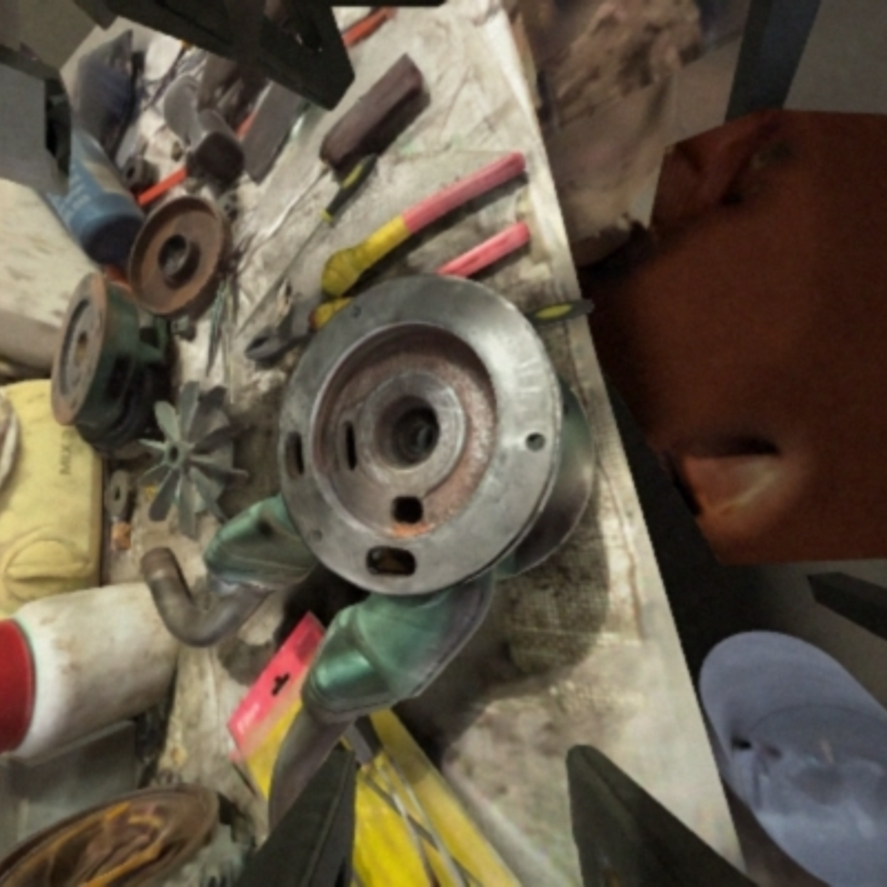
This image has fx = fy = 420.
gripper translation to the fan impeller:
Left by 156 mm, up by 27 mm, forward by 226 mm.
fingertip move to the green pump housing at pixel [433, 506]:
Left by 2 mm, up by 31 mm, forward by 78 mm.
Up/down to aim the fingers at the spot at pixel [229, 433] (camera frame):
Up.
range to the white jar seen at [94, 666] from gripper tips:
281 mm.
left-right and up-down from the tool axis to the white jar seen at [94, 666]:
Left by 205 mm, down by 96 mm.
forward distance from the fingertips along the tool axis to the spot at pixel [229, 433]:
225 mm.
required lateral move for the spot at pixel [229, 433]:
Left.
